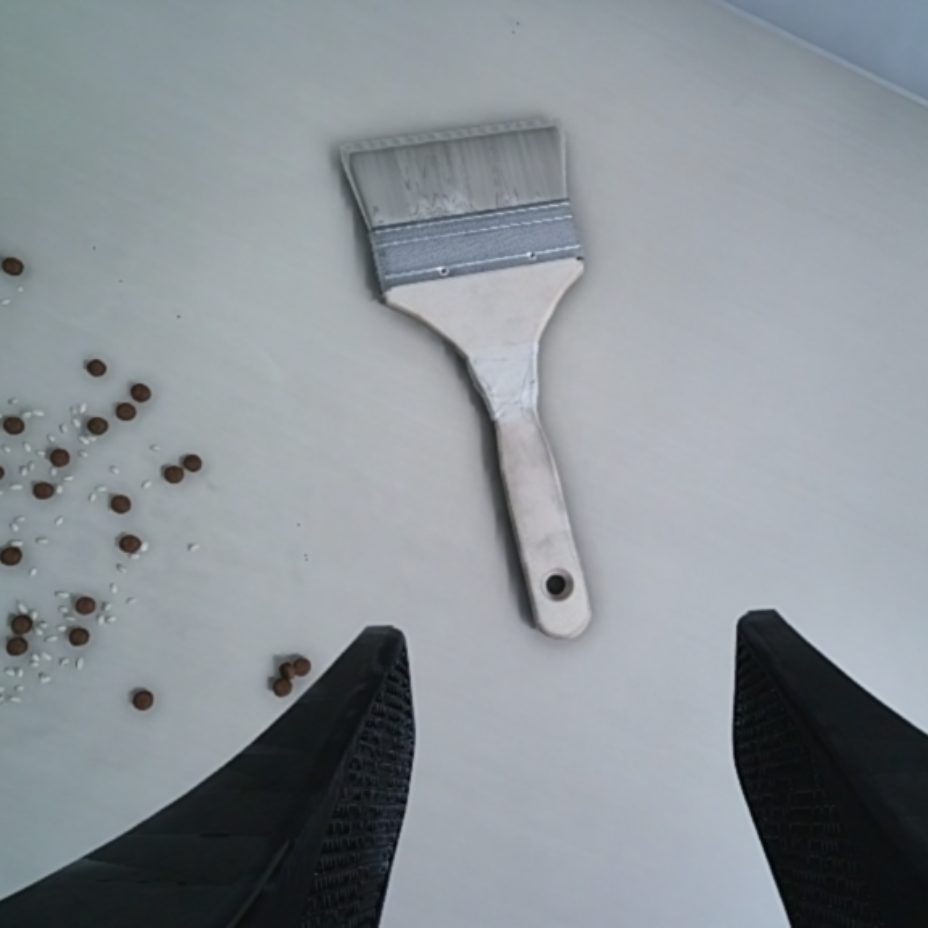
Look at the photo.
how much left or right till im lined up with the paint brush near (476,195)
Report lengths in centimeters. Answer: 3.4 centimeters to the left.
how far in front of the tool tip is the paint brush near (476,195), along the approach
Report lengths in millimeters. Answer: 283 millimeters.
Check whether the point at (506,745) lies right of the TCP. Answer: No.
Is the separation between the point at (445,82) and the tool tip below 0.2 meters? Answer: No.
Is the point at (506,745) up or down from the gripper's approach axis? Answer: Down.
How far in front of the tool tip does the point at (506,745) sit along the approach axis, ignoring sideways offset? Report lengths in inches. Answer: 6.7 inches.
